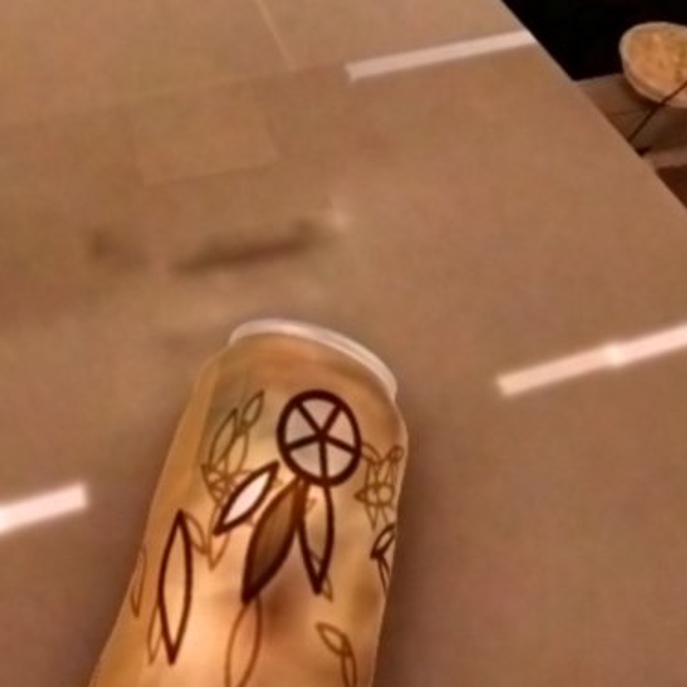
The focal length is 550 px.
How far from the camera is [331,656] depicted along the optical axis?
122 mm

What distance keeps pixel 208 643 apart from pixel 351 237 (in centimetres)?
16.6

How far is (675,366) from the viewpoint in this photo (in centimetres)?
24.0

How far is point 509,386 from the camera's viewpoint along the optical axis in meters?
0.223

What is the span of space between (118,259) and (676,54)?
119.6cm

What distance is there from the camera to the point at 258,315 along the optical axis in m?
0.216

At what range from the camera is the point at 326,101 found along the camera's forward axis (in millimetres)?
272

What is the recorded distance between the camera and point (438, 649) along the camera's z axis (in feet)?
0.599

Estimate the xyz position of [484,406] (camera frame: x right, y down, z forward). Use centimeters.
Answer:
(4.6, 2.1, 21.8)

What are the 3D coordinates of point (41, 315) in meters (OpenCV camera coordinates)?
(-0.119, -0.011, 0.197)

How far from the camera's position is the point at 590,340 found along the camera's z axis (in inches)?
9.38

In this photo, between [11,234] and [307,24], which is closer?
[11,234]

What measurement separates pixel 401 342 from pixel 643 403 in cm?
8.7

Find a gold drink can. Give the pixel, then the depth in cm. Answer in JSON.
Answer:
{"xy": [213, 651], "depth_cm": 11.5}

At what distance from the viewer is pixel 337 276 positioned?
0.753 feet

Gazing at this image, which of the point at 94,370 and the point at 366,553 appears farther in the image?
the point at 94,370

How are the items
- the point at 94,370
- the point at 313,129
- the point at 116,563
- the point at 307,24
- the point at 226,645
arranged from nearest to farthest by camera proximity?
1. the point at 226,645
2. the point at 116,563
3. the point at 94,370
4. the point at 313,129
5. the point at 307,24

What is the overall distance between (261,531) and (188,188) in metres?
0.165
